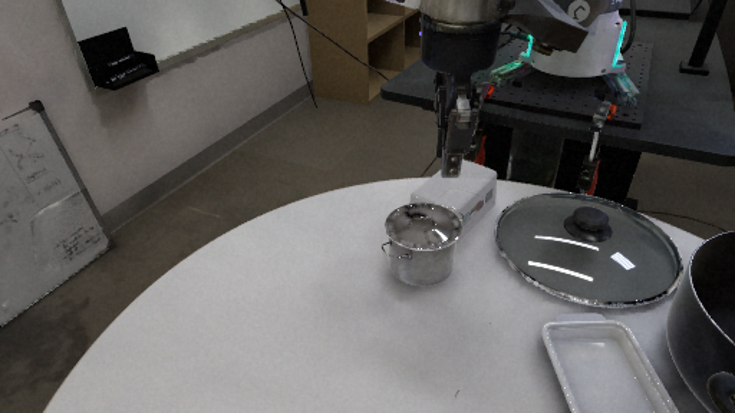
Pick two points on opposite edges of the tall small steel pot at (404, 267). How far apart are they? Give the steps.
Actual span ≈ 8.4 cm
Edge pixels: (389, 261), (453, 264)
Apparent span = sqrt((453 - 389)^2 + (264 - 261)^2) = 64 px
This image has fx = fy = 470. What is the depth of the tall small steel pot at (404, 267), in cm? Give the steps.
Depth = focal length * actual span / apparent span = 470 * 8.4 / 64 = 61.7 cm
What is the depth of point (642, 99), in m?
0.829
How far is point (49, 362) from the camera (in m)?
1.410
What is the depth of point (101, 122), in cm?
174.9
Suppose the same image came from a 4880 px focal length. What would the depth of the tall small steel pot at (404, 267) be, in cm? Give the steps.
Depth = focal length * actual span / apparent span = 4880 * 8.4 / 64 = 640.5 cm
